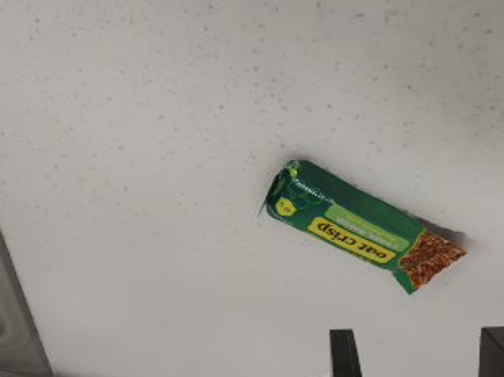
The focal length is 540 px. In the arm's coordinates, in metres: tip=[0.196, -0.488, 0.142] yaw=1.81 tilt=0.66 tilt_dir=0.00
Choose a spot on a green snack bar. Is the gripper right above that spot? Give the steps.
Green snack bar: pixel (340, 216)
Going straight down, the gripper lands at: (431, 66)
Offset right in the image: about -0.042 m
Offset up in the image: about -0.091 m
Image right, in the arm's axes = (cos(yaw), sin(yaw)) = (cos(1.81), sin(1.81)) = (-0.237, 0.972)
Image up, in the arm's axes = (-sin(yaw), cos(yaw)) = (-0.972, -0.237)
Move = offset right * image right + offset up * image up = -0.042 * (-0.237, 0.972) + (-0.091) * (-0.972, -0.237) = (0.098, -0.019) m
New position = tip + move = (0.196, -0.488) + (0.098, -0.019) = (0.294, -0.507) m
Distance to move = sqrt(0.098^2 + (-0.019)^2) = 0.100 m
Lined up (within 0.02 m)? 0.100 >= 0.02, so no
